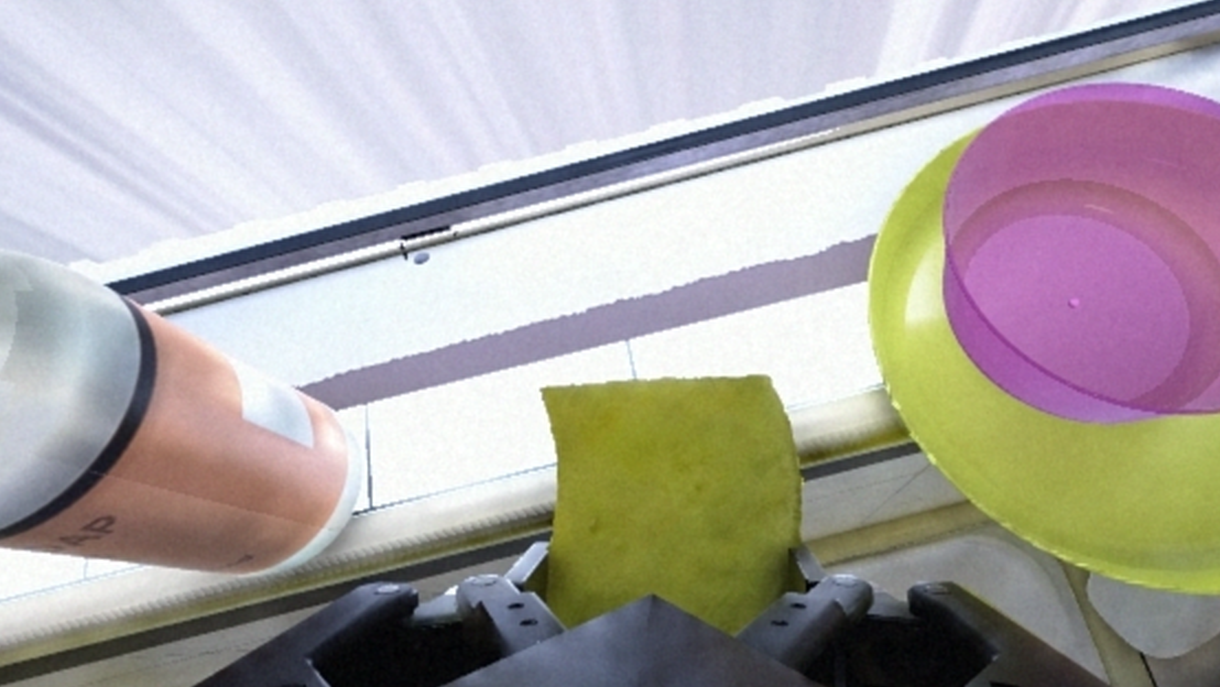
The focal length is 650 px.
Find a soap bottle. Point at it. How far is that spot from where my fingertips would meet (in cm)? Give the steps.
Where the fingertips would meet: at (672, 571), depth: about 19.6 cm
Soap bottle: at (47, 443), depth: about 13.7 cm
Ahead = object depth - fingertip depth = 13.7 - 19.6 = -5.9 cm
Right of the fingertips: about -13.0 cm
Down from the fingertips: about -4.3 cm
Straight-line distance = sqrt(ahead^2 + right^2 + down^2) = sqrt((-5.9)^2 + (-13.0)^2 + (-4.3)^2) = 14.9 cm
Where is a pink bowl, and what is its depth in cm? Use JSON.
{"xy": [1080, 227], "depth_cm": 25.6}
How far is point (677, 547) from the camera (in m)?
0.18
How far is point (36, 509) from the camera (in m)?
0.14
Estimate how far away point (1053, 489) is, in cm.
22.2
